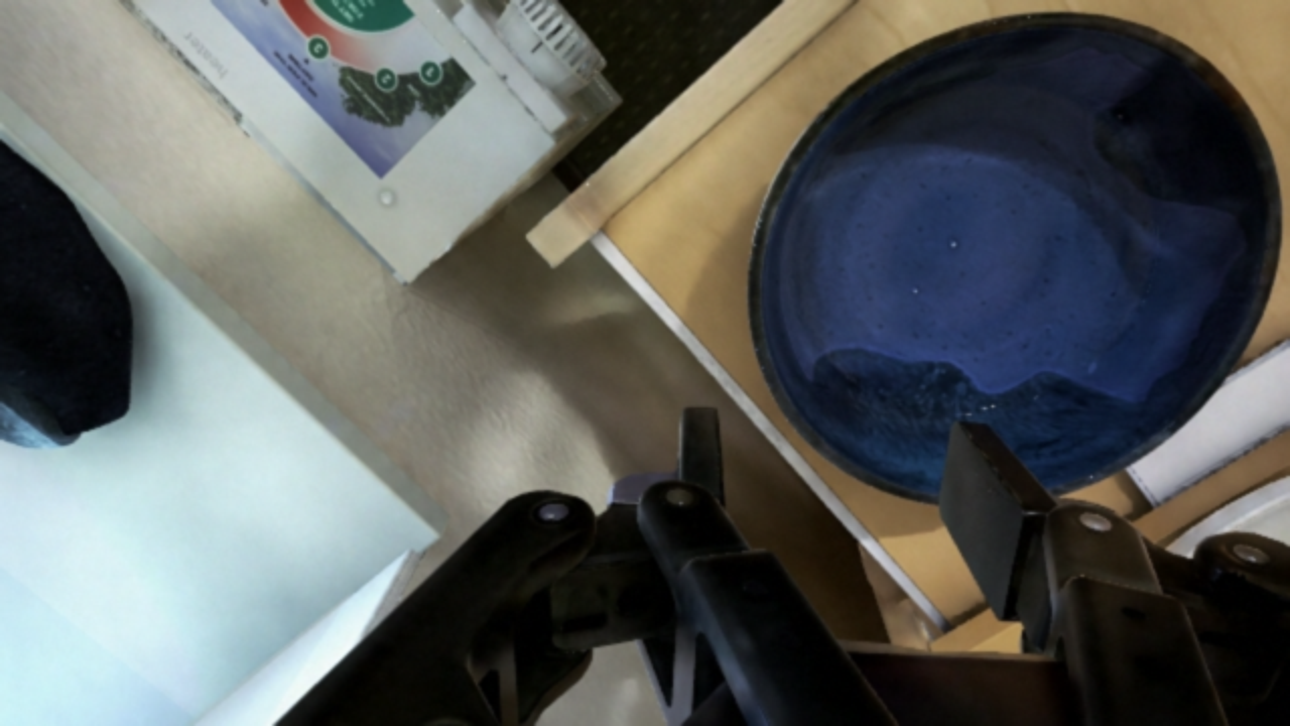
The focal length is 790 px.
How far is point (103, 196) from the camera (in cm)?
29.1
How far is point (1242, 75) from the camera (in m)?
0.317
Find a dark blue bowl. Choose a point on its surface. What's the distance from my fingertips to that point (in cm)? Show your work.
Where the fingertips would meet: pixel (826, 449), depth ~ 16.7 cm
Dark blue bowl: pixel (1095, 208), depth ~ 32.6 cm
Ahead = object depth - fingertip depth = 32.6 - 16.7 = 15.9 cm
Right of the fingertips ~ 14.7 cm
Down from the fingertips ~ -8.2 cm
Distance = sqrt(ahead**2 + right**2 + down**2) = sqrt(15.9**2 + 14.7**2 + (-8.2)**2) = 23.2 cm
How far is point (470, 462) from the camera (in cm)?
40.0
